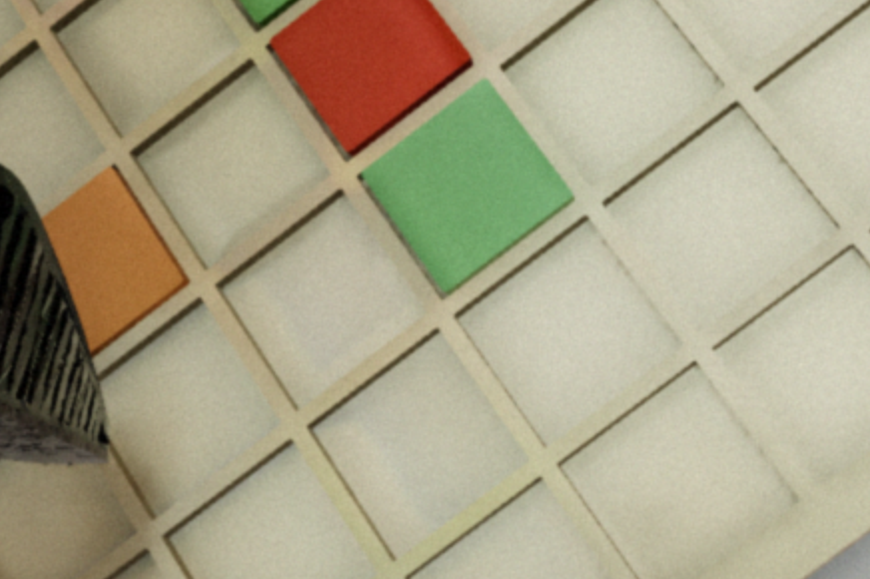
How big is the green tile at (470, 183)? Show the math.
Real size ~ 2.5 cm
Endpoints: (403, 234), (531, 138)
Apparent size = sqrt((531 - 403)**2 + (234 - 138)**2) = 160 px
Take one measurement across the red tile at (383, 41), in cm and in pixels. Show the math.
Real size ~ 2.5 cm
Endpoints: (309, 99), (432, 4)
Apparent size = sqrt((432 - 309)**2 + (99 - 4)**2) = 155 px
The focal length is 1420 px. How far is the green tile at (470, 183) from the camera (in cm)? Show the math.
Distance from the camera = focal length * real size / apparent size = 1420 * 2.5 / 160 = 22.2 cm
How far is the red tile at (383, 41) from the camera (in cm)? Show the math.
Distance from the camera = focal length * real size / apparent size = 1420 * 2.5 / 155 = 22.9 cm
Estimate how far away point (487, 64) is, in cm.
22.7
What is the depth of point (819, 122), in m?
0.22
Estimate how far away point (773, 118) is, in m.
0.22
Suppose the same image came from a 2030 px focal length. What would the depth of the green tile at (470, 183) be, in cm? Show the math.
Distance from the camera = focal length * real size / apparent size = 2030 * 2.5 / 160 = 31.7 cm
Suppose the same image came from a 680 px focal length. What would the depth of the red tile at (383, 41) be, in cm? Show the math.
Distance from the camera = focal length * real size / apparent size = 680 * 2.5 / 155 = 11.0 cm
